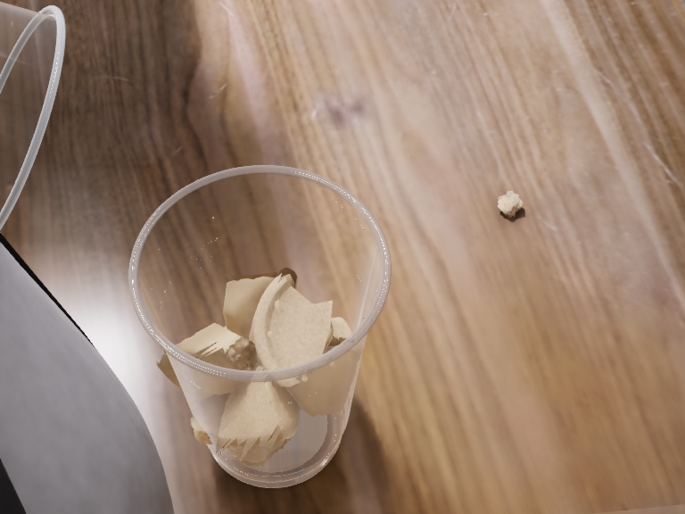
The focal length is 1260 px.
far object the clear cup at (291, 211) vs the spot at pixel (53, 403): the clear cup at (291, 211)
the spot at pixel (450, 94) vs the spot at pixel (34, 281) closest: the spot at pixel (34, 281)
the spot at pixel (450, 94) ↔ the clear cup at (291, 211) distance: 20.4 centimeters
dist the spot at pixel (34, 281) to the spot at pixel (550, 471): 36.0 centimeters
direct distance the spot at pixel (94, 297)–the spot at pixel (518, 471): 21.3 centimeters
